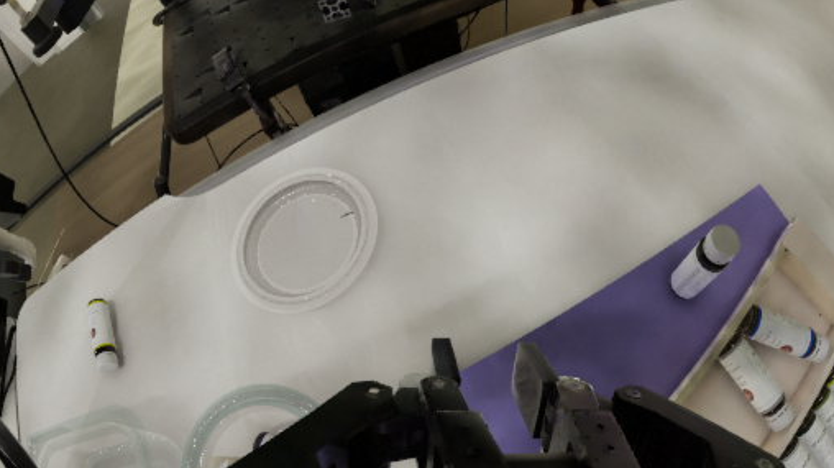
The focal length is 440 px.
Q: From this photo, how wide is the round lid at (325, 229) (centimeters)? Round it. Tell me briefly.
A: Just about 13cm.
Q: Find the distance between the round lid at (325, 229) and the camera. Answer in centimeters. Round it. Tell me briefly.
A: 36cm or so.
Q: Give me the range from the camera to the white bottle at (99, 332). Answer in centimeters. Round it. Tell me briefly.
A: It's about 36cm away.
